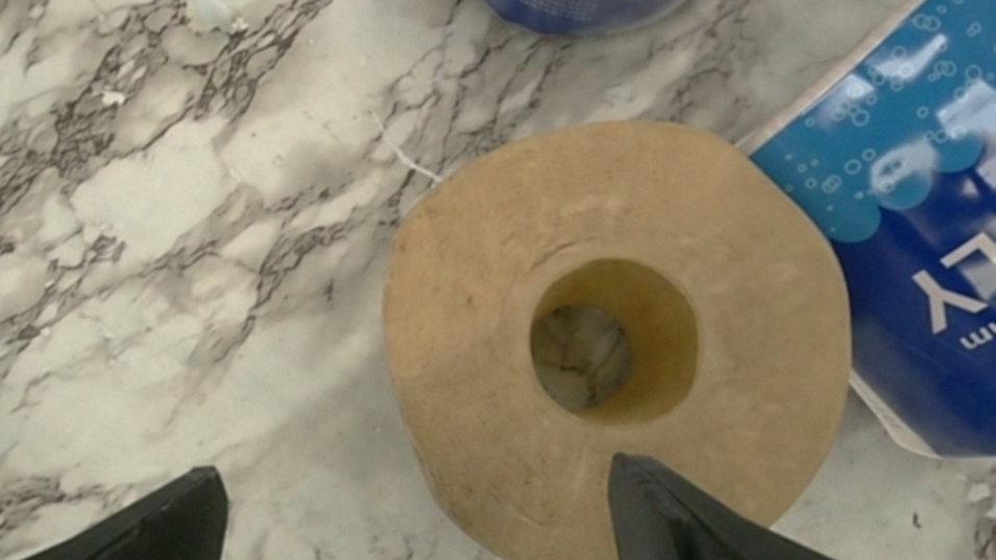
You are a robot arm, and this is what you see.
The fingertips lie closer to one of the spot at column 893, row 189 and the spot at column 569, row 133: the spot at column 569, row 133.
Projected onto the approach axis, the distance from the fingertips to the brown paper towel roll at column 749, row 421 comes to 3.4 centimetres.
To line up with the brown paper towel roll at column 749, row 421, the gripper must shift right.
